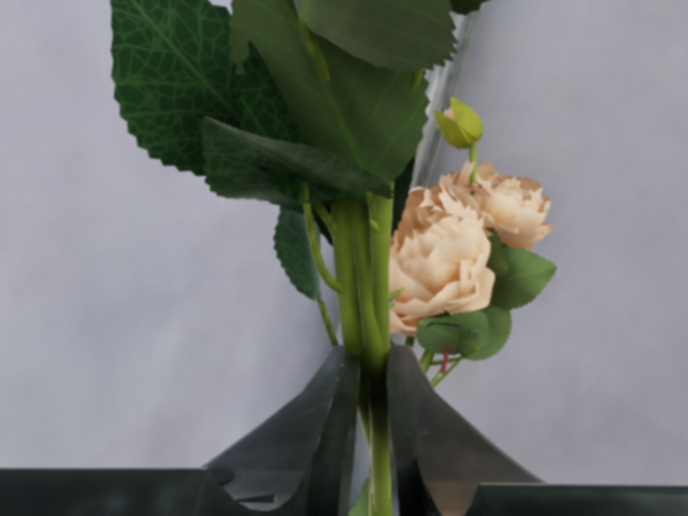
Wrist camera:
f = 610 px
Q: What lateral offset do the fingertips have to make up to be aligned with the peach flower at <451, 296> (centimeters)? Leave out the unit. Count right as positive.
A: +3.1
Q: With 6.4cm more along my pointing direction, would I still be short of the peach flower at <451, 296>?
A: Yes.
